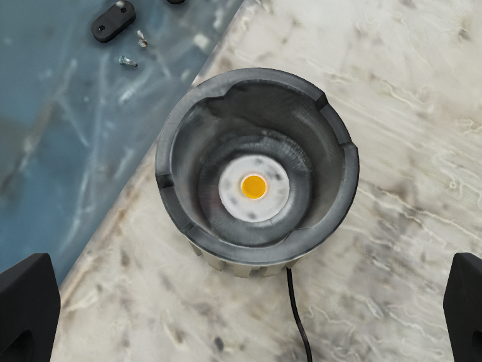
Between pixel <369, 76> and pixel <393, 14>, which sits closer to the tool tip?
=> pixel <369, 76>
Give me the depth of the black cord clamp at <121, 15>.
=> 24.2 centimetres
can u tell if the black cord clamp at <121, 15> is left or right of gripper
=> left
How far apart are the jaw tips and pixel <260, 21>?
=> 15.6 centimetres
